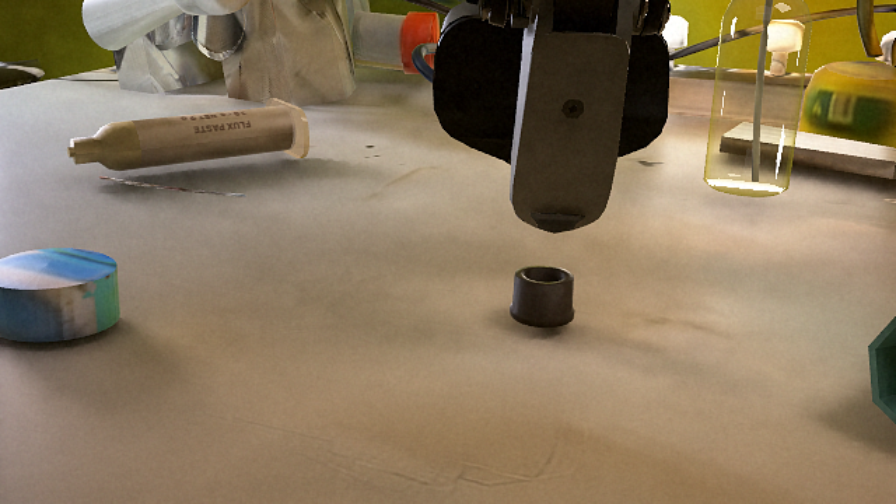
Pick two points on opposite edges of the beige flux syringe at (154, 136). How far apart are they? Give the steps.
Real size ≈ 8.9 cm
Edges: (70, 143), (307, 126)
Apparent size = √((307 - 70)² + (143 - 126)²) = 238 px
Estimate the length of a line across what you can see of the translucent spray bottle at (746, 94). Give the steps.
Real size ≈ 3.0 cm
Edges: (714, 91), (800, 101)
Apparent size = √((800 - 714)² + (101 - 91)²) = 87 px
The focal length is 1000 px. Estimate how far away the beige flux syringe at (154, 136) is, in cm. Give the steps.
Distance from the camera = focal length · real size / apparent size = 1000 · 8.9 / 238 = 37.4 cm
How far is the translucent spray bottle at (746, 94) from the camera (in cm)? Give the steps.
Distance from the camera = focal length · real size / apparent size = 1000 · 3.0 / 87 = 34.5 cm
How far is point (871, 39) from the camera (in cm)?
46.7
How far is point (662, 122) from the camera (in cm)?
25.1
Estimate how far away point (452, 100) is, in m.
0.252
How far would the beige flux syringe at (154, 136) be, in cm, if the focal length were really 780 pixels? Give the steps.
Distance from the camera = focal length · real size / apparent size = 780 · 8.9 / 238 = 29.2 cm
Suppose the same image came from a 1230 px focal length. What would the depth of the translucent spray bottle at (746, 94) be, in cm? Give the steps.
Distance from the camera = focal length · real size / apparent size = 1230 · 3.0 / 87 = 42.4 cm
